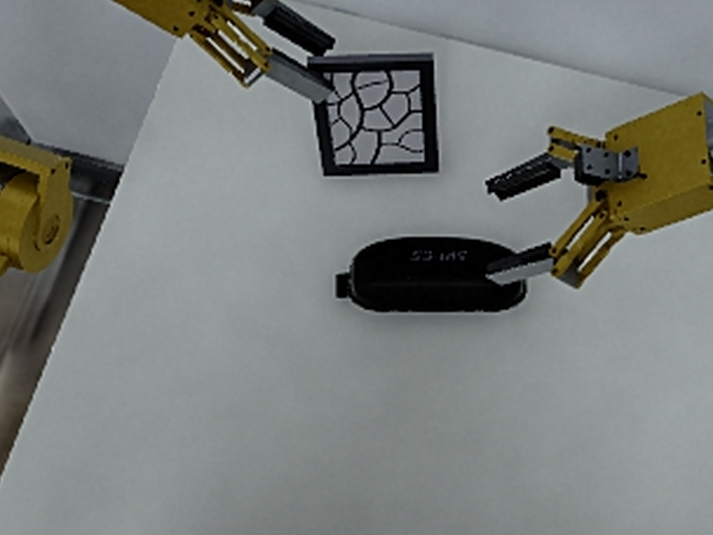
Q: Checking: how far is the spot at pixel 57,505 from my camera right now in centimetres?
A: 127 cm
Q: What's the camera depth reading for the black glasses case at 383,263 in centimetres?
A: 126 cm
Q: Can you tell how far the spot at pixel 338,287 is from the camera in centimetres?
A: 130 cm
